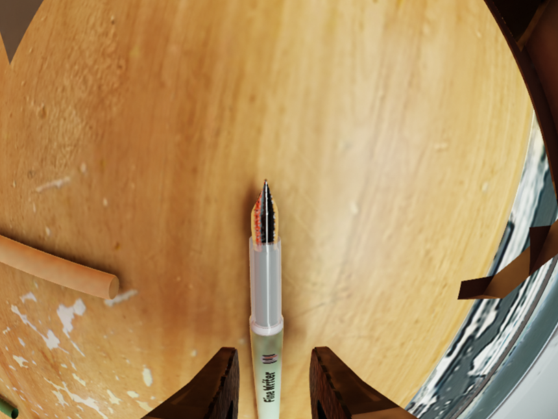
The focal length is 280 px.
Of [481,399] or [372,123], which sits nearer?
[372,123]

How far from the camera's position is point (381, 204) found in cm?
8.7

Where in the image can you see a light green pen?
[270, 338]

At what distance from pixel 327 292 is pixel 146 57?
98 millimetres

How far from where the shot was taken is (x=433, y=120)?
80 millimetres

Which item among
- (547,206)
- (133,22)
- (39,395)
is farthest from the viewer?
(39,395)

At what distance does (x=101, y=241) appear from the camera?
0.088 metres

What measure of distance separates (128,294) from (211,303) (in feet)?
0.110

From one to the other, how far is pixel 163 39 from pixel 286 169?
0.056 metres

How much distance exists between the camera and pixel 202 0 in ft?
0.221

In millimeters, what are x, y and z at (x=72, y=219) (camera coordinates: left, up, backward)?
(76, -4, -85)

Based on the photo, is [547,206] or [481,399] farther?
[481,399]

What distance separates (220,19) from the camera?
0.070 metres

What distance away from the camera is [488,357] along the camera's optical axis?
0.395ft

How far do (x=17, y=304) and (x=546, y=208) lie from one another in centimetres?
27.2

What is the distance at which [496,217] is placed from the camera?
0.090 meters

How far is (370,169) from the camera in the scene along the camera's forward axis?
8.4 cm

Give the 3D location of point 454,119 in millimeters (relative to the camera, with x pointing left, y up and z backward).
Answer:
(-59, 30, -80)
